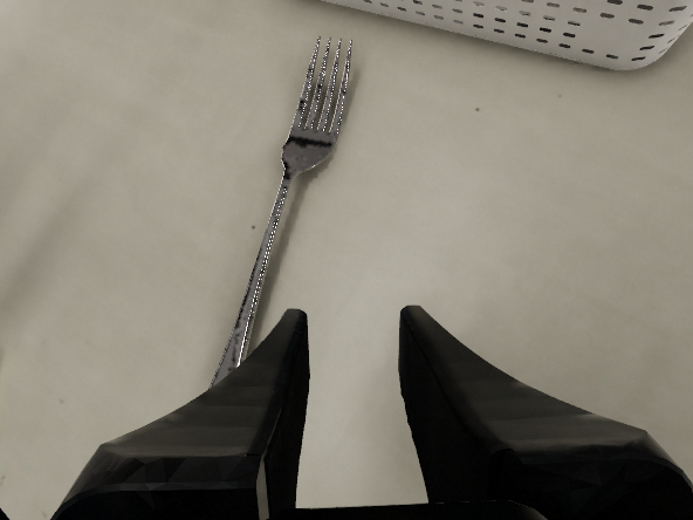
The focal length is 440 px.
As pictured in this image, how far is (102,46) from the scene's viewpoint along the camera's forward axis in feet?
0.876

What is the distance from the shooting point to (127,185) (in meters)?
0.243

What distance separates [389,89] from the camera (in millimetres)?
209

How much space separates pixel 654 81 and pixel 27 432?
0.338 metres

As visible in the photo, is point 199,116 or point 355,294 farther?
point 199,116

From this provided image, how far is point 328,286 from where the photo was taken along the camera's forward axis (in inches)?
7.96

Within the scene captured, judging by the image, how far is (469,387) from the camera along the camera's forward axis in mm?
78

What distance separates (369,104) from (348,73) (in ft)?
0.060

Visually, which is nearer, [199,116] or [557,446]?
[557,446]

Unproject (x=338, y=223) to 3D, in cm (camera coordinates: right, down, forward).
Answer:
(-0.4, -1.9, 20.5)

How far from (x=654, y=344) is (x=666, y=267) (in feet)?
0.095

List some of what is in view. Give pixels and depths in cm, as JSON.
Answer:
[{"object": "silver metal fork", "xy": [307, 152], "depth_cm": 21.0}]

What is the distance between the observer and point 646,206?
17.2 cm

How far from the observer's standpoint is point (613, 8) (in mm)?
149

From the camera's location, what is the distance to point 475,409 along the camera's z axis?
0.228 feet

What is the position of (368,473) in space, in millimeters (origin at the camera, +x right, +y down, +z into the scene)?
(8, 84, 186)

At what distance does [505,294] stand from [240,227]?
0.416 ft
